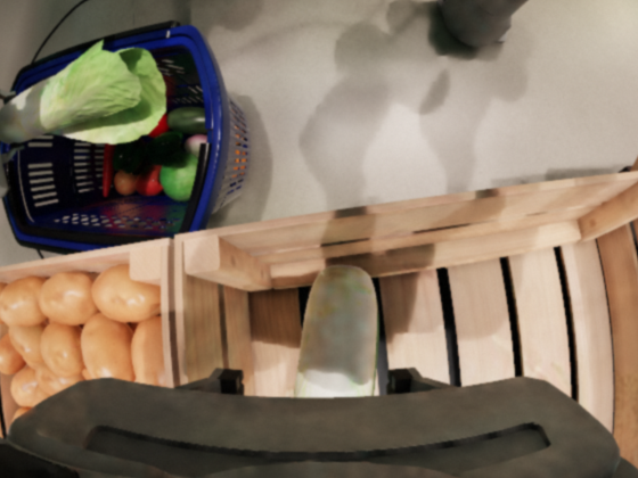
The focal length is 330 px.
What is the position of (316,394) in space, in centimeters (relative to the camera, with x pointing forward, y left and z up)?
(25.4, 0.2, -12.9)

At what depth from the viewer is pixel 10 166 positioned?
41.3cm

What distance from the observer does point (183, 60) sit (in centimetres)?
40.4

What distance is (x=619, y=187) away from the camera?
0.673 ft

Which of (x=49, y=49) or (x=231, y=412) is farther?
(x=49, y=49)

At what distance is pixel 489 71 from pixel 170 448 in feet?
2.746

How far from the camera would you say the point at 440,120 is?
66.6cm

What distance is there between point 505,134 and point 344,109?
379 mm

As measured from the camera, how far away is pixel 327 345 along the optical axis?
0.264m

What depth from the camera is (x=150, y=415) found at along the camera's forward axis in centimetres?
9.2

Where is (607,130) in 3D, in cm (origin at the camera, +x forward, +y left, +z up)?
(61.9, -78.2, 28.5)

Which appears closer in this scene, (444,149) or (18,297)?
(18,297)

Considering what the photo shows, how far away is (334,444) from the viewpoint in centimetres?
8.5

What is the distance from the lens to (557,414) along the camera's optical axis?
0.082 metres

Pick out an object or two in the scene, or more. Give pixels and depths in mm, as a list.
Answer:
- dark green cucumber (193, 123): 634 mm

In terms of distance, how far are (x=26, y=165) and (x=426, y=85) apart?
33.53 inches

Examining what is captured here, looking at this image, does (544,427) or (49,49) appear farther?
(49,49)

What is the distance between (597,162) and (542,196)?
72.8 cm
